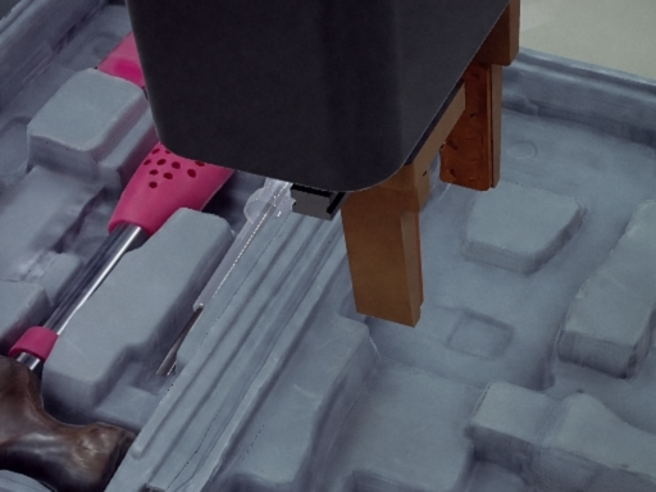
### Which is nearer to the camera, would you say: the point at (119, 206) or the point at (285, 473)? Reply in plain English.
The point at (285, 473) sits closer.

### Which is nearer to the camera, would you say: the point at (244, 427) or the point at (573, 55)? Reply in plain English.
The point at (244, 427) sits closer.

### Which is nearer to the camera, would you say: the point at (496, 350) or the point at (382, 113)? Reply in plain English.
The point at (382, 113) sits closer.

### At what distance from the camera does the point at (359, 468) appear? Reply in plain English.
33.9 centimeters from the camera.

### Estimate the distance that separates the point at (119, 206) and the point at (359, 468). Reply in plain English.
Roughly 9.9 centimeters.

